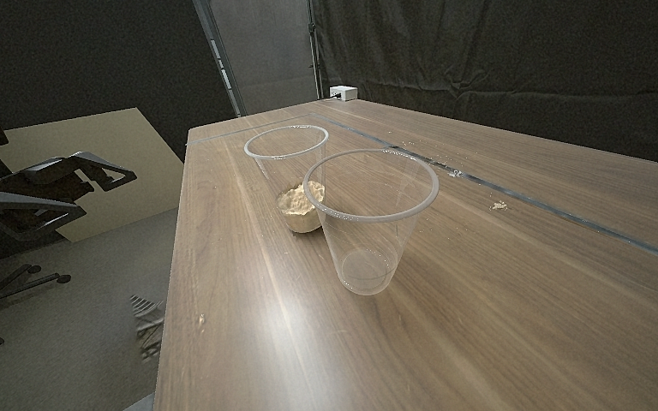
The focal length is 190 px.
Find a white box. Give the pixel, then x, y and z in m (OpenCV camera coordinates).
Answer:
[348,94], at (0.089, -0.510, 0.875)

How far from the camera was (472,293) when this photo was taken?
187mm

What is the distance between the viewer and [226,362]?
0.163m

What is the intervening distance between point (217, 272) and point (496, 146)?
0.571 m

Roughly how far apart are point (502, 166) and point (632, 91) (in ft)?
0.770

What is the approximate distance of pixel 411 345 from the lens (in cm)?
16.0

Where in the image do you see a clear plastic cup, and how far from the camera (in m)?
(345,192), 0.193 m

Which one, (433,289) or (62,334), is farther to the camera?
(62,334)

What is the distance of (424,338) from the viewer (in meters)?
0.163

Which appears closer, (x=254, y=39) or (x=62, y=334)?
(x=62, y=334)

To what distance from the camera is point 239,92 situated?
1753mm

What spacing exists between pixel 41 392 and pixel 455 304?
5.722 feet

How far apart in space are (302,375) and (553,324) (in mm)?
215

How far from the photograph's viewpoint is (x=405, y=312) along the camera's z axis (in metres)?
0.180

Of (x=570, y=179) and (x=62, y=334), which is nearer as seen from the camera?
(x=570, y=179)

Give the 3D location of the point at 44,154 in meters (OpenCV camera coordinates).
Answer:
(-1.987, -0.356, 1.327)

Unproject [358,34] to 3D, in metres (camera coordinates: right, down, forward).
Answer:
(0.117, -0.675, 0.751)

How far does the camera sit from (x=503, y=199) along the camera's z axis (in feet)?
0.932

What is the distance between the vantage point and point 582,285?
0.183 metres
